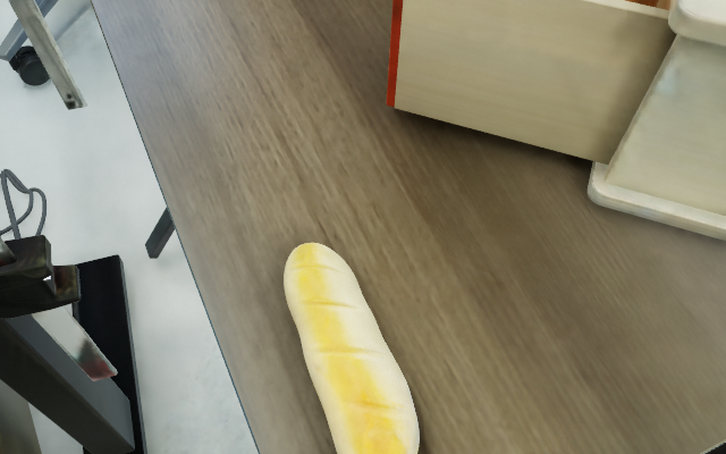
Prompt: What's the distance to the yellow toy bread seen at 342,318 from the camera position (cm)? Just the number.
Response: 25.4

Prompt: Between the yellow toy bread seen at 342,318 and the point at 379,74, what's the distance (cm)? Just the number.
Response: 15.8

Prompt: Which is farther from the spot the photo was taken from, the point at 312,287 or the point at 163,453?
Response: point at 163,453

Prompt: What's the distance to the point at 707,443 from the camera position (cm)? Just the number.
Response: 25.5

